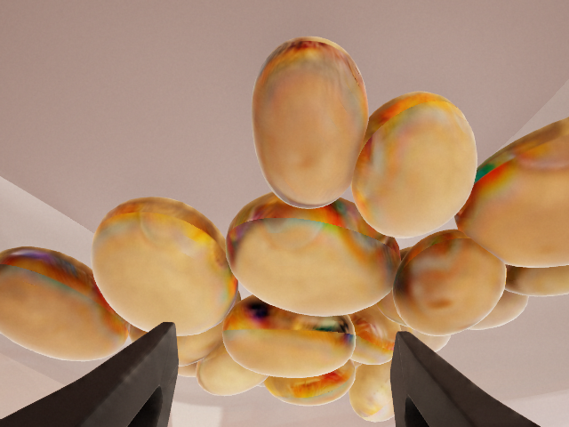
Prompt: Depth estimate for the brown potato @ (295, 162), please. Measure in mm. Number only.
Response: 149

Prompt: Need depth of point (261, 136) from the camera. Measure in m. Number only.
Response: 0.150

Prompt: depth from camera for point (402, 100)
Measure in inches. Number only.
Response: 5.7

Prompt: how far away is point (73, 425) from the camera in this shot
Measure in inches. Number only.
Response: 2.5

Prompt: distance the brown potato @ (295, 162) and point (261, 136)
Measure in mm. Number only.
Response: 13

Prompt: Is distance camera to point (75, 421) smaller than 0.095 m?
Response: yep

